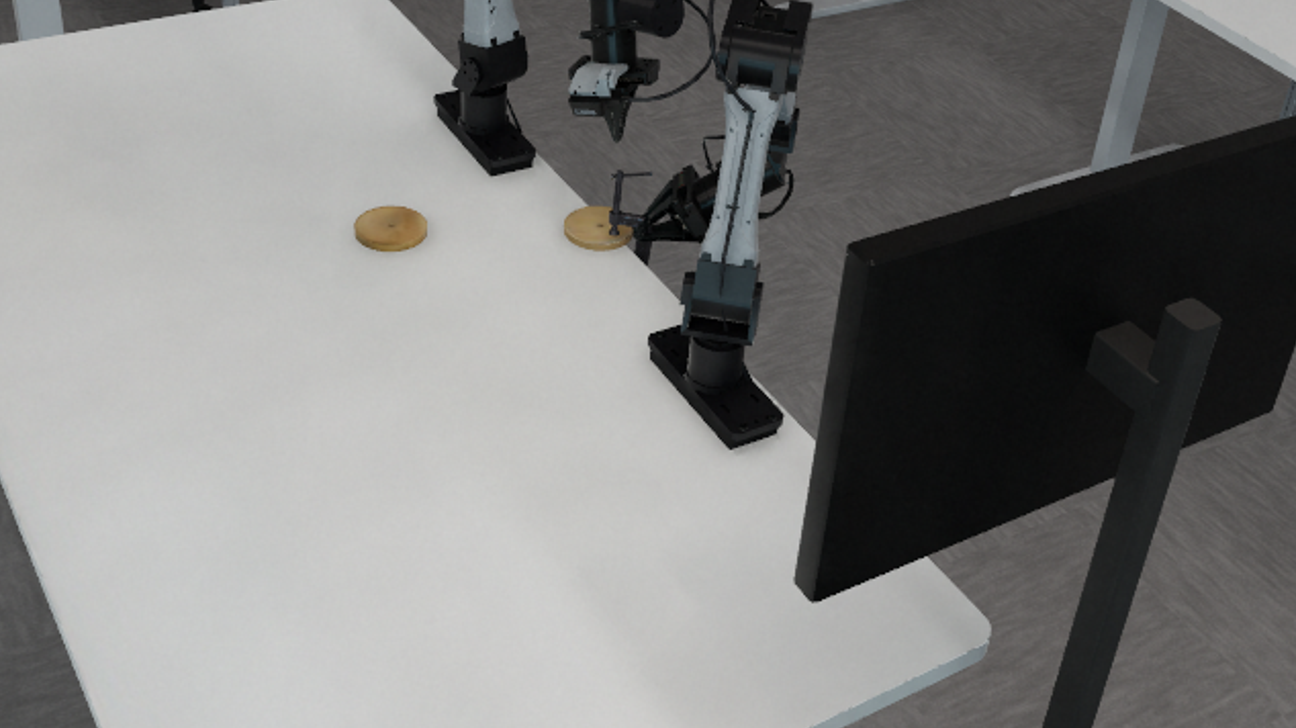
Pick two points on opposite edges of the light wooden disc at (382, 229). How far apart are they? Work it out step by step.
Real size ≈ 9.1 cm
Opposite edges: (354, 229), (427, 229)
Apparent size = 427 − 354 = 73 px
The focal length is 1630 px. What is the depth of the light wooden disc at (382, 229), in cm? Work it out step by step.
Distance from the camera = focal length × real size / apparent size = 1630 × 9.1 / 73 = 203.2 cm
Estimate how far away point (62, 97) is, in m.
2.27
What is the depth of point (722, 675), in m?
1.53
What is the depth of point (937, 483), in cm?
129.1
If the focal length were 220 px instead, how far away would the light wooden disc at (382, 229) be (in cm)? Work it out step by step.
Distance from the camera = focal length × real size / apparent size = 220 × 9.1 / 73 = 27.4 cm
